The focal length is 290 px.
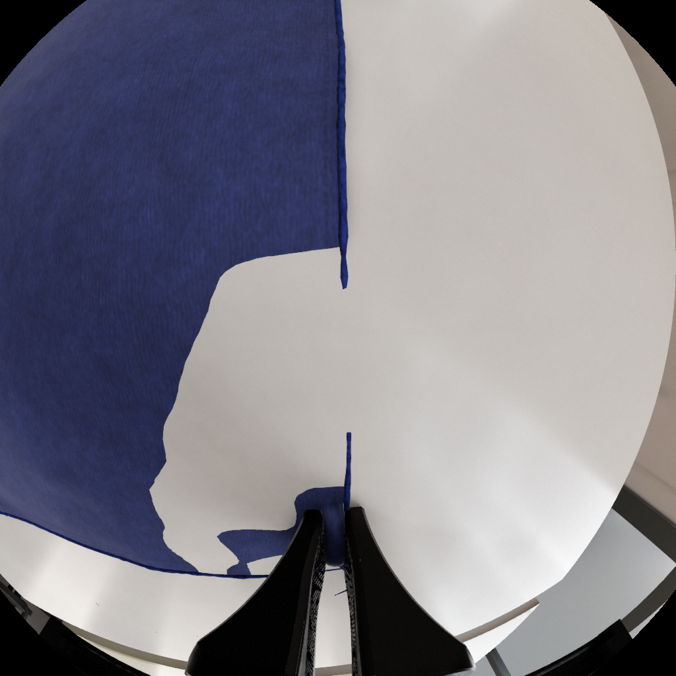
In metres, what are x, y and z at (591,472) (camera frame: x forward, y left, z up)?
(0.128, -0.171, -0.091)

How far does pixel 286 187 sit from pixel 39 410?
125mm

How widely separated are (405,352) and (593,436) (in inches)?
5.72

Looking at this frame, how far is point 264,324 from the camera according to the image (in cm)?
7.7

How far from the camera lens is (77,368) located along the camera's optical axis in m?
0.069

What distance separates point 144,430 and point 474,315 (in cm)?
11.4

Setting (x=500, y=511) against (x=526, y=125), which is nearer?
(x=526, y=125)

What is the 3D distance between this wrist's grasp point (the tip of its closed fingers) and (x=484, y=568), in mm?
127

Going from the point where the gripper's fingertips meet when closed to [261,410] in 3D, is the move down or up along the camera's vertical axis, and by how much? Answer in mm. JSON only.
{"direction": "up", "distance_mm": 53}

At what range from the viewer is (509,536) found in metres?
0.124

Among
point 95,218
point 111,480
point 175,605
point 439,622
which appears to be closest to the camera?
point 95,218

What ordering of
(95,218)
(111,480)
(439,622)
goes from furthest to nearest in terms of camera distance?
1. (439,622)
2. (111,480)
3. (95,218)

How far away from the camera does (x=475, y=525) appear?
11.3cm

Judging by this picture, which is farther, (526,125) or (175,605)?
(175,605)

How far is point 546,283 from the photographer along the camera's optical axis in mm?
88

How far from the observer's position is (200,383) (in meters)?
0.078

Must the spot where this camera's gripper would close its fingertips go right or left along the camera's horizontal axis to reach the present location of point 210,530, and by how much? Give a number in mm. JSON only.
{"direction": "left", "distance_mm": 49}

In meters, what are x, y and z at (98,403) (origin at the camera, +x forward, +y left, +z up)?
(0.072, 0.080, -0.022)

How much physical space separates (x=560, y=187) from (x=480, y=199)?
4.7 centimetres

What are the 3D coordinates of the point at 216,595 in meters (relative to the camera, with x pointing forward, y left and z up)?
(0.102, 0.065, -0.138)

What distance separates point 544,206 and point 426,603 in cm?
23.3

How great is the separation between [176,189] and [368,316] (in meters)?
0.065

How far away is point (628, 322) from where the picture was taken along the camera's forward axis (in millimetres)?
104

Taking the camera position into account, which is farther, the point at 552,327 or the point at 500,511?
the point at 500,511

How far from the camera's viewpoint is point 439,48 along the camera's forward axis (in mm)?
63

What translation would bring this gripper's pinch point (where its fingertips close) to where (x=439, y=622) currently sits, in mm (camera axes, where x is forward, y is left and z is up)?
(52, -87, -165)

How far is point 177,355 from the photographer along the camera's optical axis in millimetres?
75
